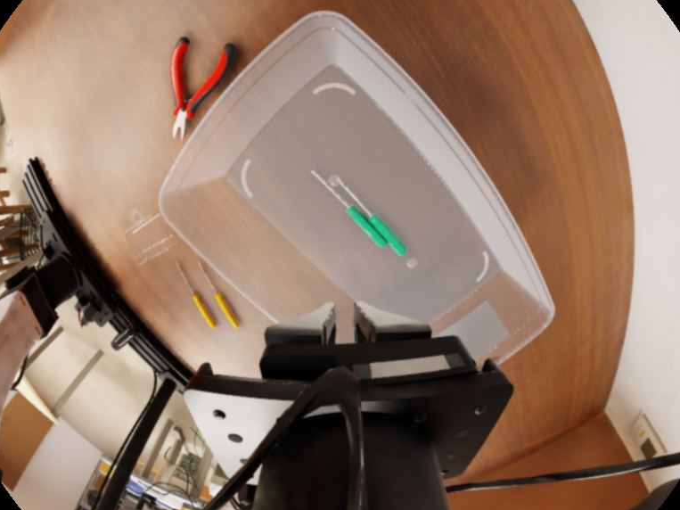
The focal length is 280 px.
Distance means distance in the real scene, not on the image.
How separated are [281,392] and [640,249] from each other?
52.1 cm

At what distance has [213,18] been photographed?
191mm

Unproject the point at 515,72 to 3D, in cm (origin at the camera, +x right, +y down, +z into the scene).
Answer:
(17.8, -18.5, 20.3)

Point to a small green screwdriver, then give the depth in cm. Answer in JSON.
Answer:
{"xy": [361, 217], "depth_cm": 26.7}

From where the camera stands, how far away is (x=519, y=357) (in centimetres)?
36.0

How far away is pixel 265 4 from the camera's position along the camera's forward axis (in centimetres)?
18.7

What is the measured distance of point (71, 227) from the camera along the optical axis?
0.952ft

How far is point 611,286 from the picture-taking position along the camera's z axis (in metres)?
0.301

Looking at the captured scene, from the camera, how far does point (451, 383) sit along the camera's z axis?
0.070 meters

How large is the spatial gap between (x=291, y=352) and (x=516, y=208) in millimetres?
288

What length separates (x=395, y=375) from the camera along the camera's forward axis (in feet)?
0.242

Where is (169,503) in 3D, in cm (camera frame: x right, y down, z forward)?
(-99.7, 145.3, 96.0)

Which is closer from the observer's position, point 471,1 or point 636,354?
point 471,1

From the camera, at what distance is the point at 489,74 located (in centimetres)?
20.8

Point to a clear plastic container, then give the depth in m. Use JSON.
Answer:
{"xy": [300, 239], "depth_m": 0.287}

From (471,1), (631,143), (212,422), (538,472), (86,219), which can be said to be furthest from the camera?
(538,472)

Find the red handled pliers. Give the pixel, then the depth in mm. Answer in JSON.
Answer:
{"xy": [180, 102], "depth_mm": 220}

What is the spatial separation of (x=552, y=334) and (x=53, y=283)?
731 mm

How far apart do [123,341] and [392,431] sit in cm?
45.5

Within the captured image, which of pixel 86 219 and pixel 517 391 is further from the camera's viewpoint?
pixel 517 391
